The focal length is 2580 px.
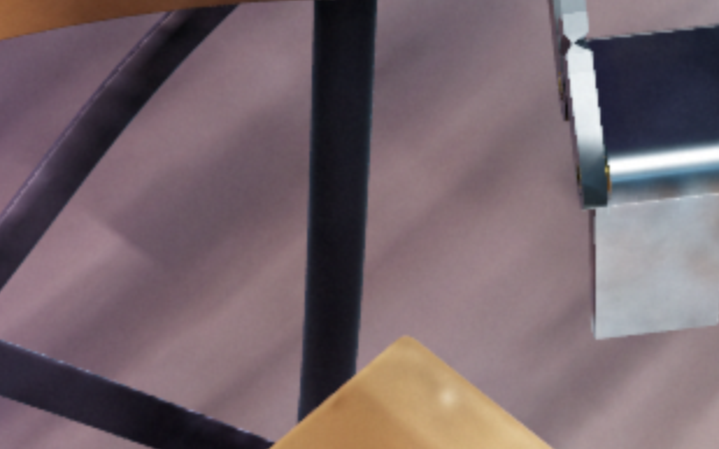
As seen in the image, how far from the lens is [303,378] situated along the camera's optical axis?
1186mm

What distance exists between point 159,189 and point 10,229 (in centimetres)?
91.0

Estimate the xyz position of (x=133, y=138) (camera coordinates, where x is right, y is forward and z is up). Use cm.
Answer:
(-17.2, 198.0, 6.6)

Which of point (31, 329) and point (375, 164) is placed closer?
point (31, 329)

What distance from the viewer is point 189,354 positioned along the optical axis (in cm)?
186.5

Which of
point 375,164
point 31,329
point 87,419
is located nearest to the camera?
point 87,419

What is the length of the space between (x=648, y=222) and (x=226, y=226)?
1.490 m

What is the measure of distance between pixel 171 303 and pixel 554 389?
28.7cm

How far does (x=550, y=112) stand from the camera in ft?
6.682

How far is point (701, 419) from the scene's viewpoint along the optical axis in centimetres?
187.2

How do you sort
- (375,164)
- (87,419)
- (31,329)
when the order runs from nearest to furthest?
(87,419), (31,329), (375,164)

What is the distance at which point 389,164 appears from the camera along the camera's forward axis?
6.526ft

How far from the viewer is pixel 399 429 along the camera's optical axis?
2.998ft

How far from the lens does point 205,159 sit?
6.478 ft

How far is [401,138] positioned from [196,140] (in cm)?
15.9

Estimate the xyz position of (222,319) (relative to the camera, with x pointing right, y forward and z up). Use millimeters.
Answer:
(-100, 1886, -69)

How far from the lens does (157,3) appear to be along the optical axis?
984 millimetres

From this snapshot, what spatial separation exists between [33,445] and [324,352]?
68.8cm

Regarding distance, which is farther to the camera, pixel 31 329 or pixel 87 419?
pixel 31 329

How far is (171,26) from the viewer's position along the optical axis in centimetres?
101.1

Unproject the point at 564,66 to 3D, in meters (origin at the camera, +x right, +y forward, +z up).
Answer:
(0.033, 0.419, 0.026)

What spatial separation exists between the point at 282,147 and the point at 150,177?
106 millimetres
